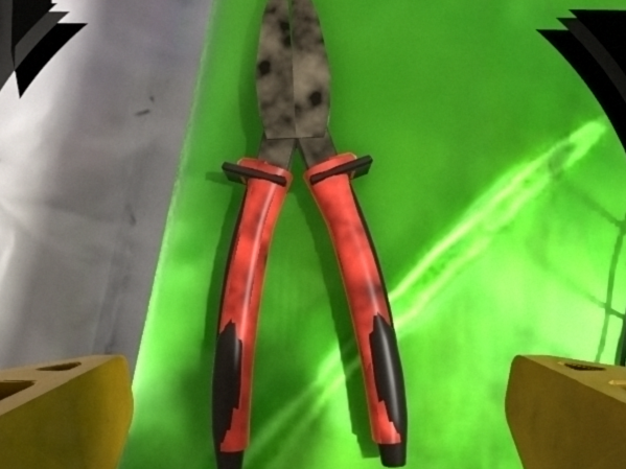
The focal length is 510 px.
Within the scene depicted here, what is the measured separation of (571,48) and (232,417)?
0.163 meters

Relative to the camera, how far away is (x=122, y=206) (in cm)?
62.3

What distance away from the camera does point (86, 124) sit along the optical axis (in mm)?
625

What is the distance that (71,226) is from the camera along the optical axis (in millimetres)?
622

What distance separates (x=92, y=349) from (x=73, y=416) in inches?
23.55

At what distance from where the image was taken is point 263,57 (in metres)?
0.184

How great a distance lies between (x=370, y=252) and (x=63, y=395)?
11.6cm

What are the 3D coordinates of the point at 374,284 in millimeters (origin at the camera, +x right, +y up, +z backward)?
(20, -17, -170)

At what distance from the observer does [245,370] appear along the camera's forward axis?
0.543 feet

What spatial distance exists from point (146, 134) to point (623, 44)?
65.8cm

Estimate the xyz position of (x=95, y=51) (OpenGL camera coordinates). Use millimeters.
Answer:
(-267, 222, -630)

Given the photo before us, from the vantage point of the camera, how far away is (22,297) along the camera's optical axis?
619 millimetres

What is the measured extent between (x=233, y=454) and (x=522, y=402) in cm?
10.2

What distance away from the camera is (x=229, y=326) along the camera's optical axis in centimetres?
16.7

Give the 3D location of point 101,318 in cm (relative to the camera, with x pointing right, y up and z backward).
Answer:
(-26.0, -10.3, -61.8)

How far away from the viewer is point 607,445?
0.223ft

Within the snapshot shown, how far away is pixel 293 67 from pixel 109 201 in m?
0.503

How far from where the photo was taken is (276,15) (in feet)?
0.613
